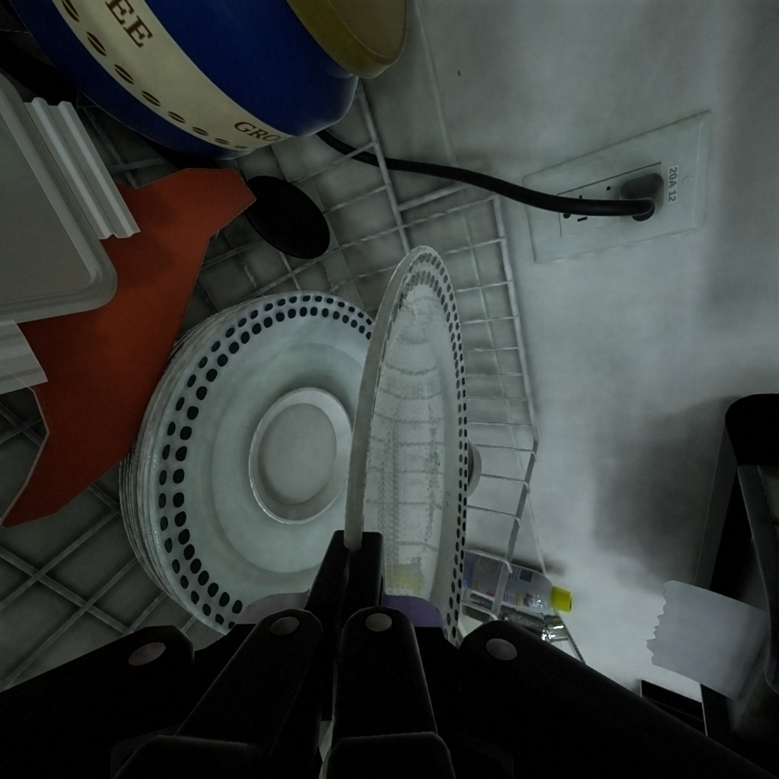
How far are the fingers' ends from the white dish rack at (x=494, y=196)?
295 millimetres
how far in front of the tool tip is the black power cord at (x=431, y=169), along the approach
181 millimetres
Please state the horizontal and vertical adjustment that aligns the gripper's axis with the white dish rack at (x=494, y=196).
97 millimetres right, then 213 millimetres up
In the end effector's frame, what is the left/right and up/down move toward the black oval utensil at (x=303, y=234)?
71 millimetres left, then 200 millimetres up
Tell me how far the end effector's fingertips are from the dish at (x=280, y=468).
173 millimetres
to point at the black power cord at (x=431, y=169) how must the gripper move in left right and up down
45 millimetres right, then 237 millimetres up
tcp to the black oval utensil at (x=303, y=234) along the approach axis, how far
220 millimetres
